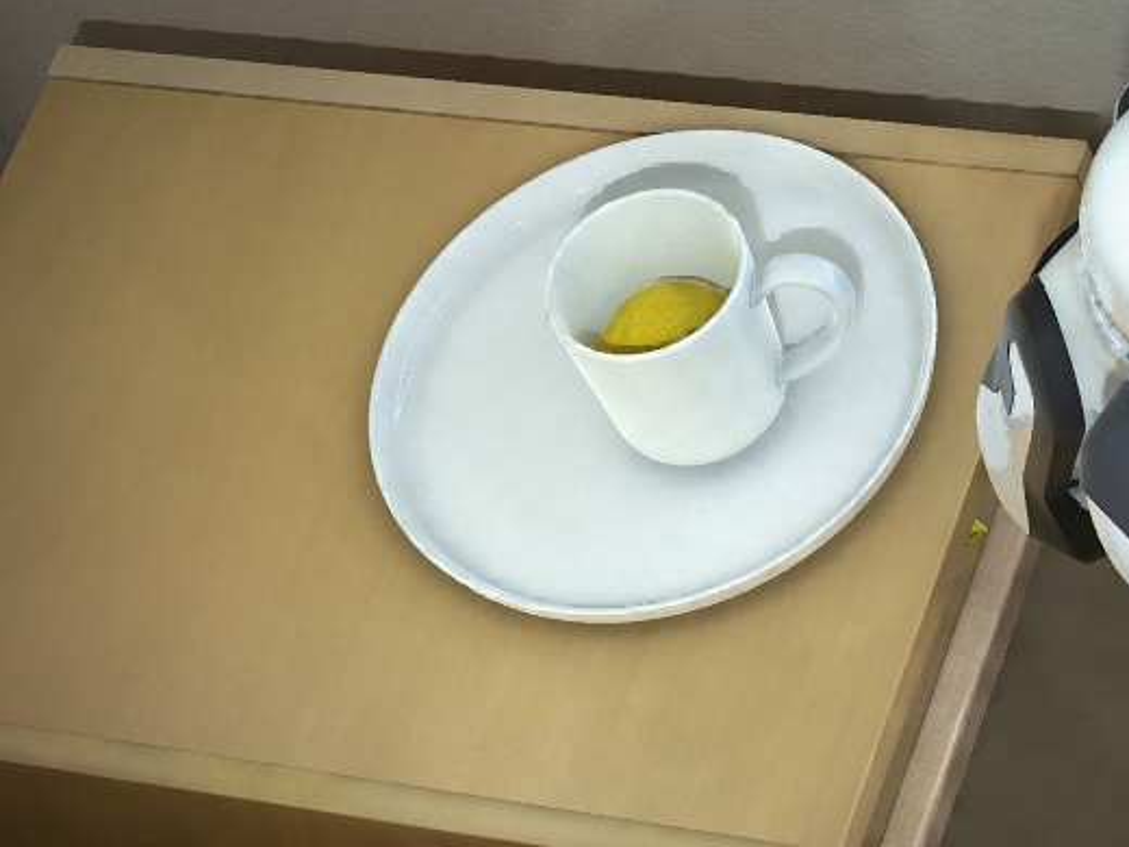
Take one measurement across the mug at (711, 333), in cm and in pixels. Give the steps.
Real size ≈ 12.0 cm
Endpoints: (584, 217), (783, 400)
Size in the image = √((783 - 584)² + (400 - 217)²) = 270 px
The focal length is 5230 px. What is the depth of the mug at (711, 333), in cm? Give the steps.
Distance = focal length × real size / size in the image = 5230 × 12.0 / 270 = 232.4 cm
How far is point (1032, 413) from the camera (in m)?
1.976
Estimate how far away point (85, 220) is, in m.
2.518
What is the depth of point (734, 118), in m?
2.435
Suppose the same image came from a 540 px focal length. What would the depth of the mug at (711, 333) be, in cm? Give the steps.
Distance = focal length × real size / size in the image = 540 × 12.0 / 270 = 24.0 cm
